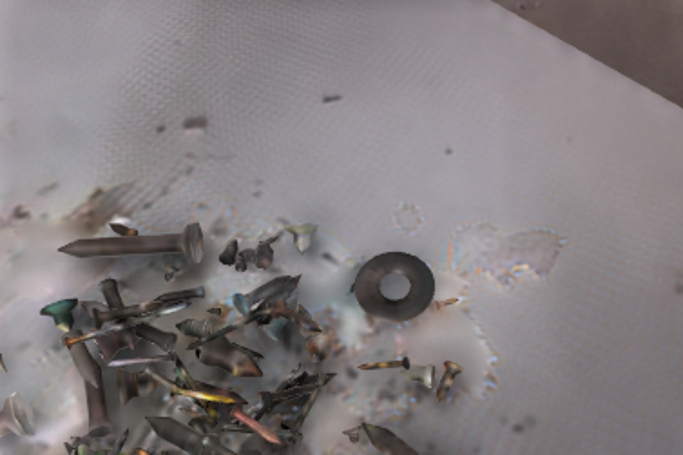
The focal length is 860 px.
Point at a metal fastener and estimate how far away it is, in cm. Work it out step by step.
Location: (111, 249)
Endpoints: (68, 242), (202, 242)
Size in pixels = 202 - 68 = 134 px
Physical size ≈ 3.3 cm
Distance from the camera = focal length · physical size / size in pixels = 860 · 3.3 / 134 = 21.2 cm
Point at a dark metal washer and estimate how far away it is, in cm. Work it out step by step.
Location: (370, 300)
Endpoints: (355, 287), (434, 287)
Size in pixels = 434 - 355 = 79 px
Physical size ≈ 2.0 cm
Distance from the camera = focal length · physical size / size in pixels = 860 · 2.0 / 79 = 21.8 cm
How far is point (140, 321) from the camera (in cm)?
19.8
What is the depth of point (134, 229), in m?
0.224
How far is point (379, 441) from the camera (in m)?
0.195
